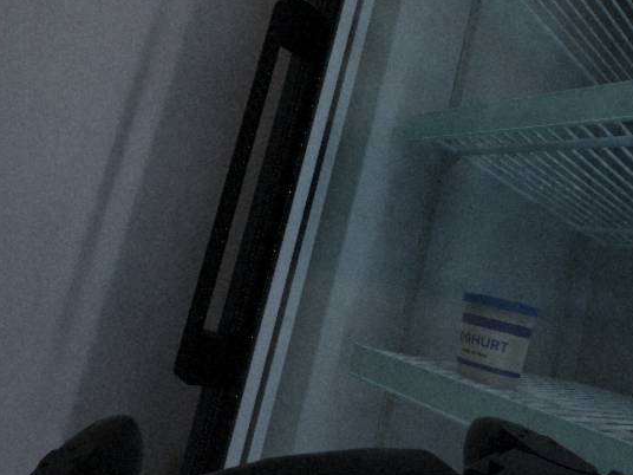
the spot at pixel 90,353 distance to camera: 23.7 inches
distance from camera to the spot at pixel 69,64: 22.1 inches
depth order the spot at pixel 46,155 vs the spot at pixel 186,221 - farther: the spot at pixel 186,221
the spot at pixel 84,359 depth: 23.5 inches
